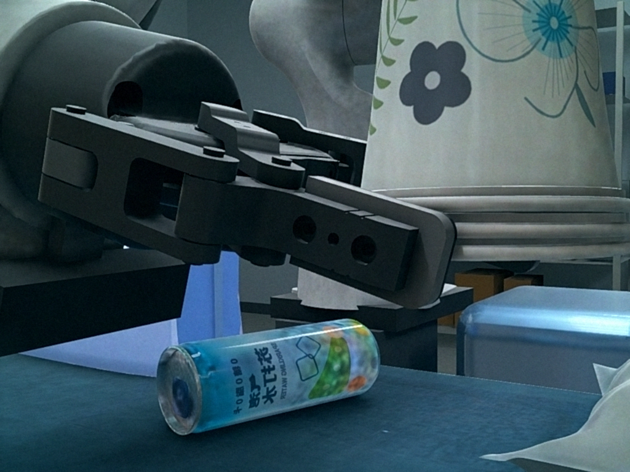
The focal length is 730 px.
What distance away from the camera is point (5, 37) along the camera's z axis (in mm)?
245

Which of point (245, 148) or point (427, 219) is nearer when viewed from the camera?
point (427, 219)

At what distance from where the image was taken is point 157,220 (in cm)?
17.9

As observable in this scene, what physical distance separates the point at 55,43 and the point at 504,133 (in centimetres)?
15.8

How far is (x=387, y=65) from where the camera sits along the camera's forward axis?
0.607 ft

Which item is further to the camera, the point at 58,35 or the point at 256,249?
the point at 58,35

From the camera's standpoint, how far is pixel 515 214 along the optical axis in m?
0.163

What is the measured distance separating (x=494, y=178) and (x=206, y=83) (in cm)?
12.6

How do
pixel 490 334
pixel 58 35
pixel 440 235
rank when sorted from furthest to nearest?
pixel 490 334
pixel 58 35
pixel 440 235

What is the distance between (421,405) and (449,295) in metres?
0.392

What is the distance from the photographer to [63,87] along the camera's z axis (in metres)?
0.233

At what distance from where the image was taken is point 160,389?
0.464 m

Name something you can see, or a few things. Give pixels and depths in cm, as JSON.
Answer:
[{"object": "blue drink can", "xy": [293, 378], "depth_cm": 46.4}]

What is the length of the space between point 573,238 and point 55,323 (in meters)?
0.181

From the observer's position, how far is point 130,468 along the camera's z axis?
392 millimetres

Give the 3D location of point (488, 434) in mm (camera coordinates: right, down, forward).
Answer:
(104, 119, 441)

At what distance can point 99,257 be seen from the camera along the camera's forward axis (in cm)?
29.2

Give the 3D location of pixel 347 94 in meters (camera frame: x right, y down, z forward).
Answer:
(0.036, -0.157, 0.815)
